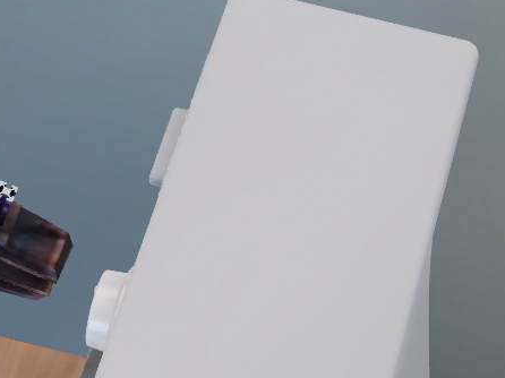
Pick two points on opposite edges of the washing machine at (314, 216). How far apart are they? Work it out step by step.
Physical size ≈ 13.4 cm
Edge pixels: (164, 181), (431, 244)
Size in pixels = √((431 − 164)² + (244 − 181)²) = 274 px
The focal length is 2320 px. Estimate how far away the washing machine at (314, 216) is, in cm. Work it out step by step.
Depth = focal length × physical size ÷ size in pixels = 2320 × 13.4 ÷ 274 = 113.5 cm
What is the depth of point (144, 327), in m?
1.09
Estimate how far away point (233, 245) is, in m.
1.12
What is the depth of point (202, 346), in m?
1.08
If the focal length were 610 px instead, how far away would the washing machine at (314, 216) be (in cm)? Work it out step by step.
Depth = focal length × physical size ÷ size in pixels = 610 × 13.4 ÷ 274 = 29.8 cm
